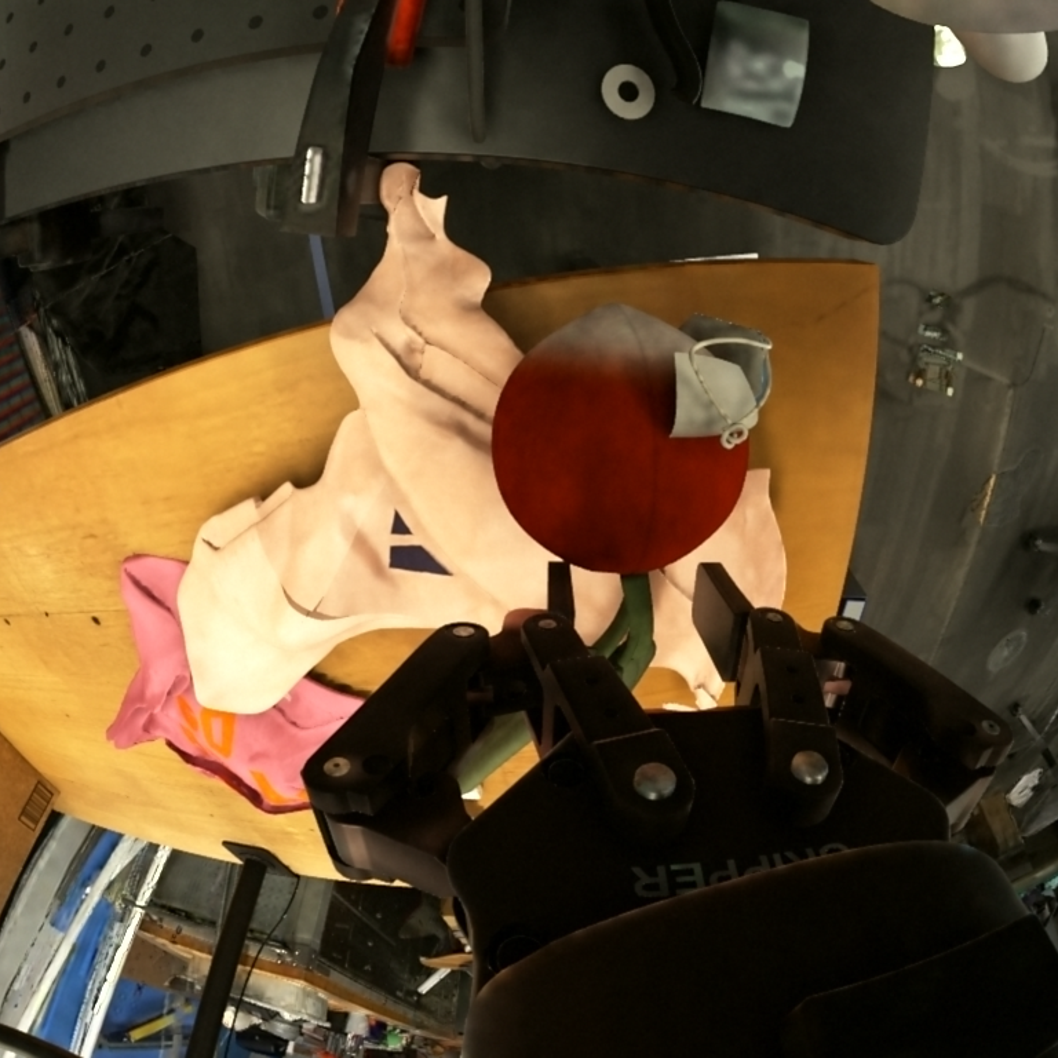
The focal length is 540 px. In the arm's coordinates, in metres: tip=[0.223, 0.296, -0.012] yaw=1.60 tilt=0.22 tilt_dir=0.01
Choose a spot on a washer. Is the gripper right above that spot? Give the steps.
Washer: at (642, 77)
Spot straight below the gripper: (614, 498)
Offset right in the picture ≈ 0.005 m
Offset up in the picture ≈ 0.165 m
Picture right, in the arm's axes = (cos(yaw), sin(yaw)) = (cos(1.60), sin(1.60)) = (-0.029, 1.000)
Picture up, in the arm's axes = (-sin(yaw), cos(yaw)) = (-1.000, -0.029)
Move = offset right · picture right + offset up · picture up = 0.005 · (-0.029, 1.000) + 0.165 · (-1.000, -0.029) = (-0.165, 0.000) m
Goal = tip + move = (0.223, 0.296) + (-0.165, 0.000) = (0.058, 0.296) m
Distance to move = √((-0.165)² + 0.000²) = 0.165 m
Lined up (within 0.02 m)? 0.165 ≥ 0.02, so no
